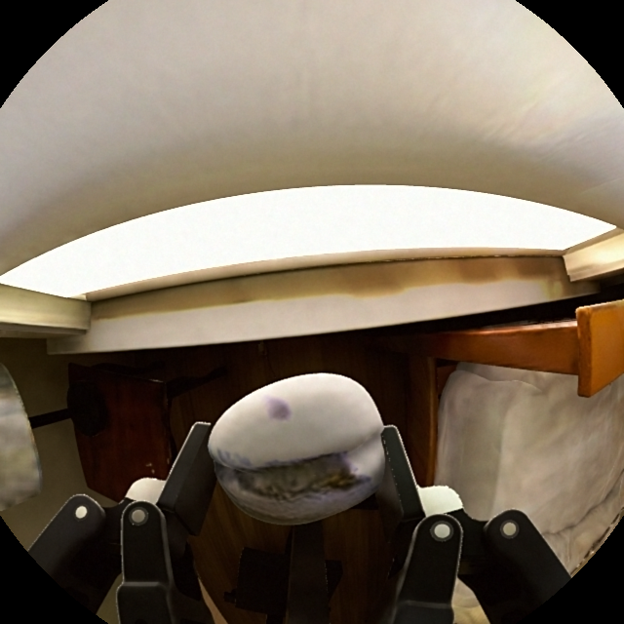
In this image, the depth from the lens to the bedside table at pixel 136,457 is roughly 46 centimetres.
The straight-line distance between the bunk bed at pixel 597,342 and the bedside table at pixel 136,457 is 81 centimetres.
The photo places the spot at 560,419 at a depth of 22 centimetres.
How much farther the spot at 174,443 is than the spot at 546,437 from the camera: 32 centimetres.
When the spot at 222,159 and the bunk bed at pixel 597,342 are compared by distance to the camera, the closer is the spot at 222,159.
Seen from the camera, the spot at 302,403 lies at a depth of 7 centimetres.
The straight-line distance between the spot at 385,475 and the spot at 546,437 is 36 centimetres.
